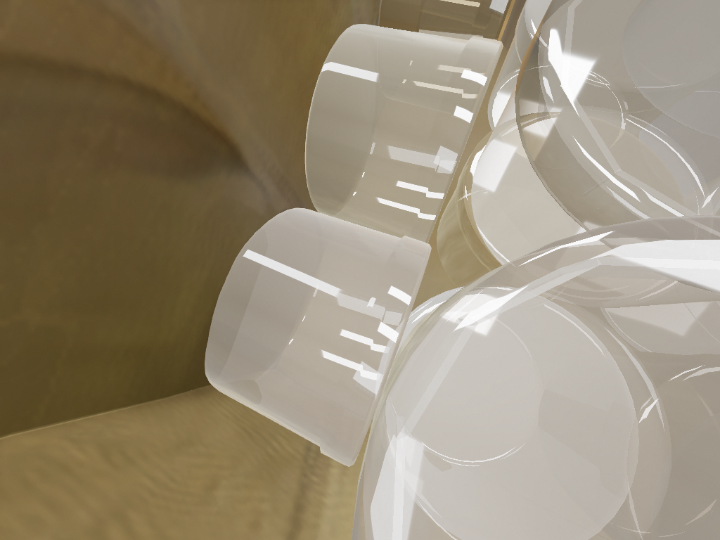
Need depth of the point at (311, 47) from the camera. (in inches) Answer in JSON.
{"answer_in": 3.9}
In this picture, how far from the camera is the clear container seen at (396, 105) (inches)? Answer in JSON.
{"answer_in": 3.6}
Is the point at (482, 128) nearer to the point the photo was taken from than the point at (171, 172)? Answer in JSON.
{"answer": false}
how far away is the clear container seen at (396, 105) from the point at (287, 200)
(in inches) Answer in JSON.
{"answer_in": 2.2}
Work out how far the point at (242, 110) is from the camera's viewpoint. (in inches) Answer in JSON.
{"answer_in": 2.9}
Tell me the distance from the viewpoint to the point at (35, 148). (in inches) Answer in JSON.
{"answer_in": 1.5}
